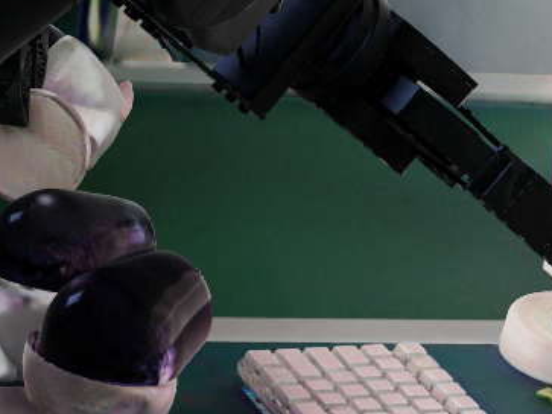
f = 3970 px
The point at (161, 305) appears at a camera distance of 221 centimeters.
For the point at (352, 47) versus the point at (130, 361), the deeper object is the point at (130, 361).
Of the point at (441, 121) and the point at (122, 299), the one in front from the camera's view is the point at (441, 121).
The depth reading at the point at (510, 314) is 251 centimeters.
